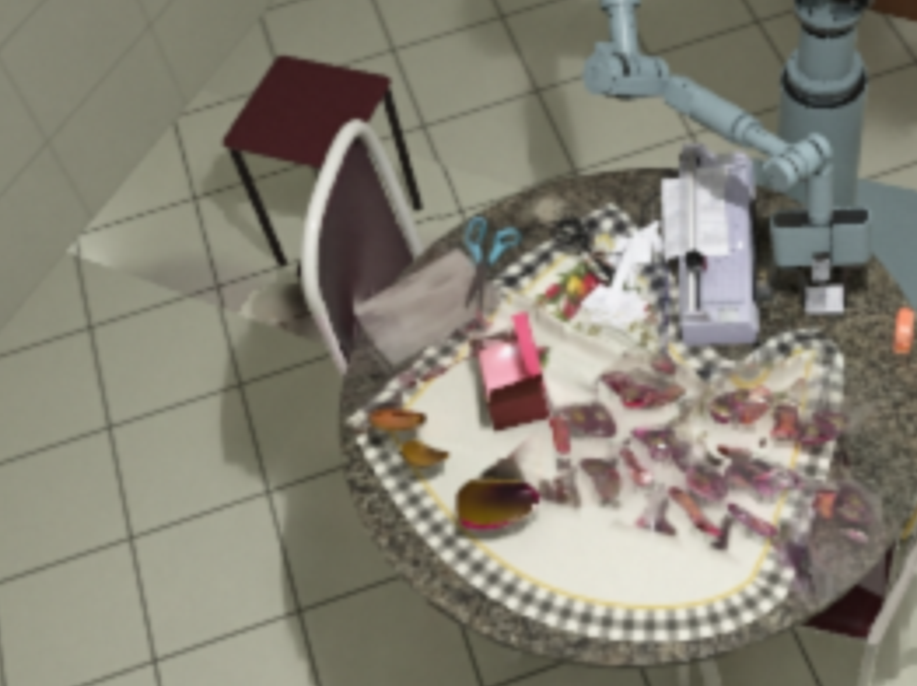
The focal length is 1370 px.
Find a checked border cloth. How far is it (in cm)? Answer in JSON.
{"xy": [617, 572], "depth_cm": 213.4}
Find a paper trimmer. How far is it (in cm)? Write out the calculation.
Pixel: (708, 292)
Opposite edges: (679, 245), (756, 245)
Size in pixels = 756 - 679 = 77 px
Actual size ≈ 13.1 cm
Distance = focal length * actual size / size in pixels = 1370 * 13.1 / 77 = 233.1 cm
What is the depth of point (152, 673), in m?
2.979
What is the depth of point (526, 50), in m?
3.876
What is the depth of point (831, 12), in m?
2.352
